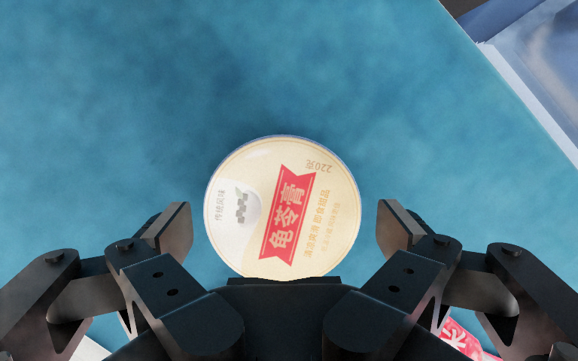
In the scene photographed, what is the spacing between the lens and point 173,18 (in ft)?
0.598

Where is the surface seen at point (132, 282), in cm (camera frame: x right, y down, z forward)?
(-3.7, 2.4, 7.6)

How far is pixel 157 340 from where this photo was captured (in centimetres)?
6.7

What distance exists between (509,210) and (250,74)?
7.32 inches

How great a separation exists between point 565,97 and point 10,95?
0.512m

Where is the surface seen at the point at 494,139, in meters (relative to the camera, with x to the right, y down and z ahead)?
(0.127, -0.025, 0.199)

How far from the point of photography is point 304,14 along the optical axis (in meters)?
0.182

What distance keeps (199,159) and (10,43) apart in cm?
12.4

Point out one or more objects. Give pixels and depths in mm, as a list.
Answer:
- round tapered container [261, 203]: 154 mm

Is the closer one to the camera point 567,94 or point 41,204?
point 41,204

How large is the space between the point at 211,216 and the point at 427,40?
15.6cm

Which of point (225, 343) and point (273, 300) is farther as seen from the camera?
point (273, 300)

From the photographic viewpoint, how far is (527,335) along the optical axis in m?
0.078

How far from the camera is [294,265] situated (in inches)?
6.33

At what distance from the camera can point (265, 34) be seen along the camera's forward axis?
18.4cm

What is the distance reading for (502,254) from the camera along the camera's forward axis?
0.313 feet

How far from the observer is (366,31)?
7.27 inches

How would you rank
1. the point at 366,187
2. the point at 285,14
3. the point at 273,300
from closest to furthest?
the point at 273,300
the point at 285,14
the point at 366,187
